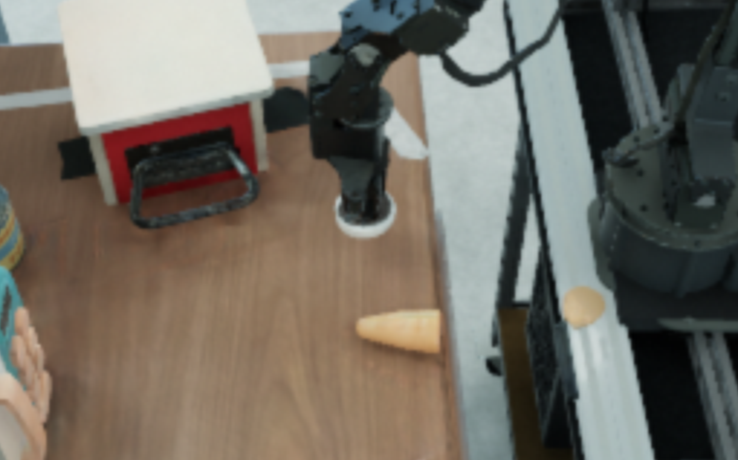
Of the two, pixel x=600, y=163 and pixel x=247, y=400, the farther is pixel x=600, y=163.
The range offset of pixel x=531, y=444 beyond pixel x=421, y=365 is 50.5 centimetres.
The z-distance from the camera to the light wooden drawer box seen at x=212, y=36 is 88.7 centimetres.
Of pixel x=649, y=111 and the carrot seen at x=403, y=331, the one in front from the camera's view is the carrot seen at x=403, y=331.
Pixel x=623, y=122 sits 98.3 centimetres from the camera.
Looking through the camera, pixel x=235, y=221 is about 90.4 centimetres away.
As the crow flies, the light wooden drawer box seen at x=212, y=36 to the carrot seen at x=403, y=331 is 27.5 centimetres.
